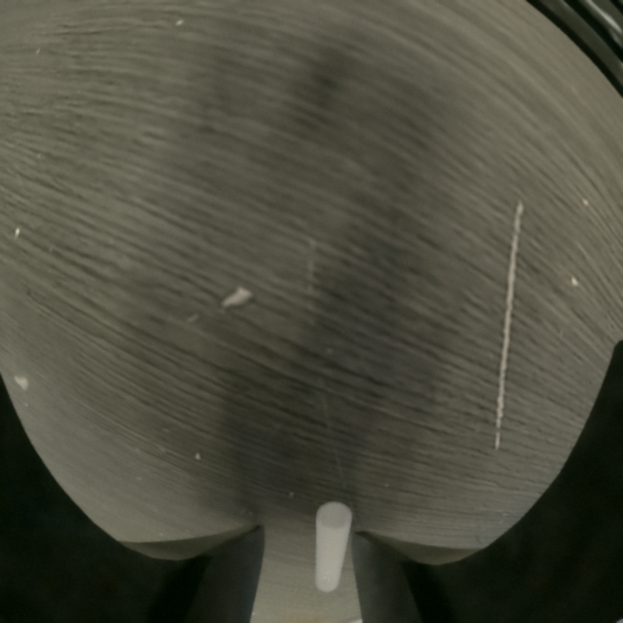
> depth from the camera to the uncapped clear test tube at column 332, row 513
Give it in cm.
Somewhere near 9.6 centimetres.
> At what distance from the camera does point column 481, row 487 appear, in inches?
I'd estimate 3.7 inches.
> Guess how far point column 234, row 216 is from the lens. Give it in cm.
Estimated at 6.4 centimetres.
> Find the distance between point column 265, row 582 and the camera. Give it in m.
Roughly 0.129 metres.
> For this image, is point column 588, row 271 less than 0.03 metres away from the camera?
no
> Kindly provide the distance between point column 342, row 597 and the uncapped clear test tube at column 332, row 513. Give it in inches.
They're about 4.7 inches apart.
